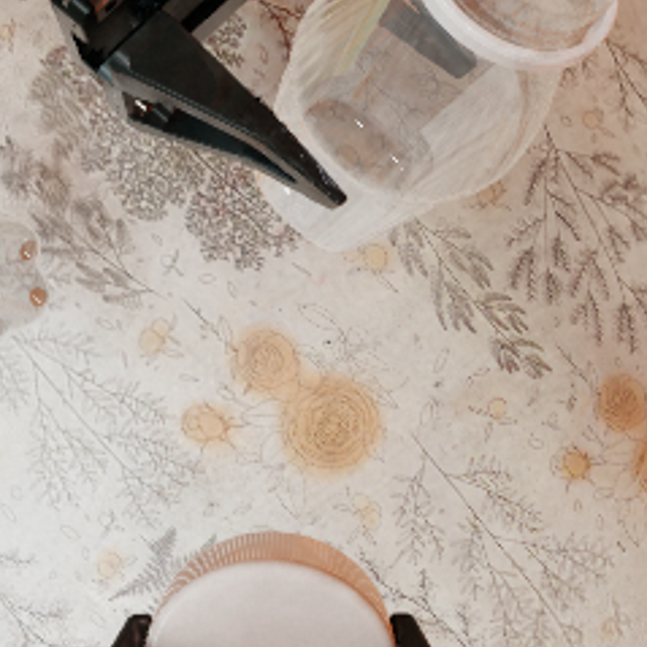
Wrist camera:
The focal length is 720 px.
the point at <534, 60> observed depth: 12.0 cm.
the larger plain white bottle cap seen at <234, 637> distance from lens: 9.3 cm.
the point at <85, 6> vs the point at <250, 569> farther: The point at <85, 6>.
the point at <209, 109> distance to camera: 18.5 cm.
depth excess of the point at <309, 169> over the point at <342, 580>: 10.7 cm.
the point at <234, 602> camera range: 9.3 cm.
